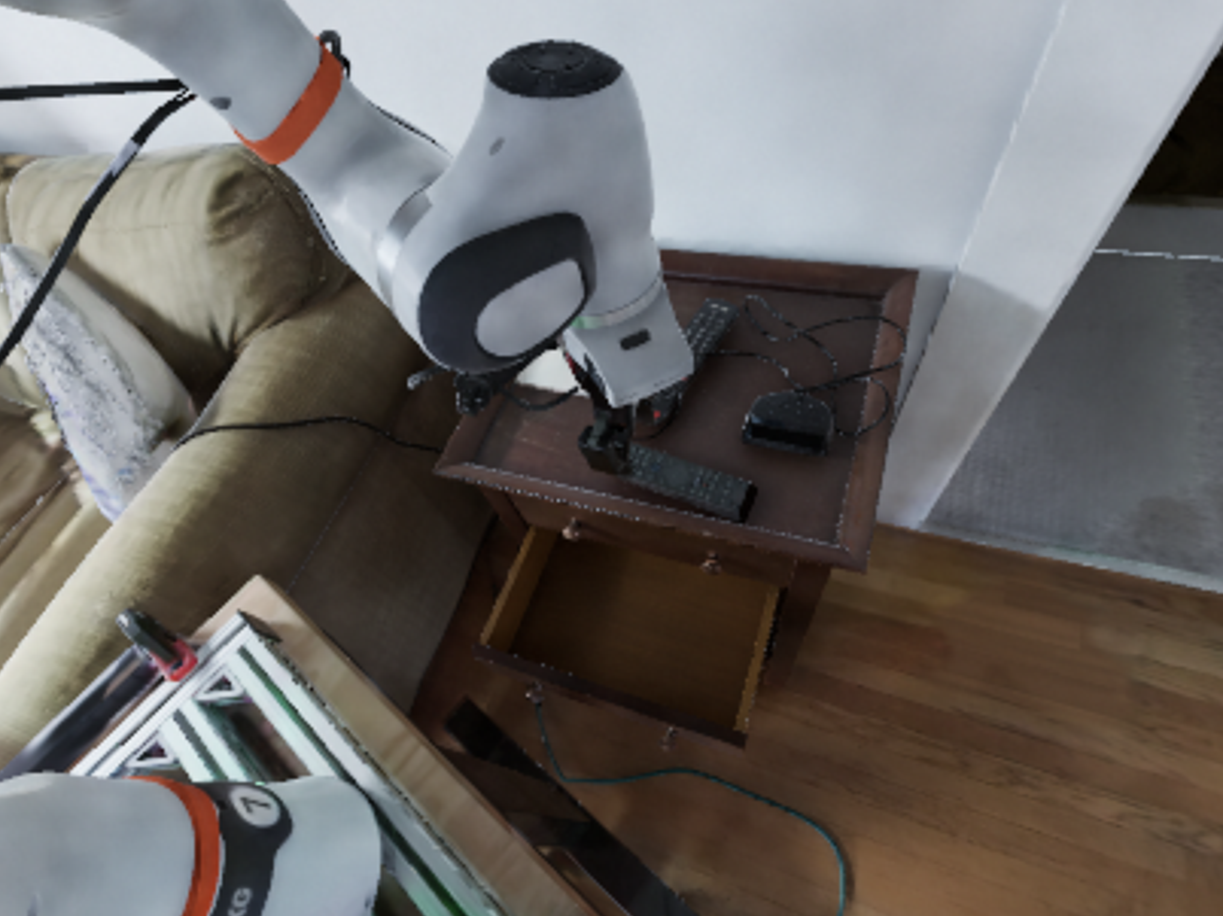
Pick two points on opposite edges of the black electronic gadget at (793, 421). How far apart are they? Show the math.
True size ≈ 9.2 cm
Endpoints: (748, 414), (833, 429)
Apparent size = sqrt((833 - 748)^2 + (429 - 414)^2) = 86 px
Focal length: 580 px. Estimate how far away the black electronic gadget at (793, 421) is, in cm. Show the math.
Depth = focal length * true size / apparent size = 580 * 9.2 / 86 = 62.0 cm
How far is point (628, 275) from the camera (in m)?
0.374
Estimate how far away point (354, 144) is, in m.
0.332
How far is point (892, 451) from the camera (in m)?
1.096
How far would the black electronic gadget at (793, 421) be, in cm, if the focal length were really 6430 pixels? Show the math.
Depth = focal length * true size / apparent size = 6430 * 9.2 / 86 = 687.9 cm
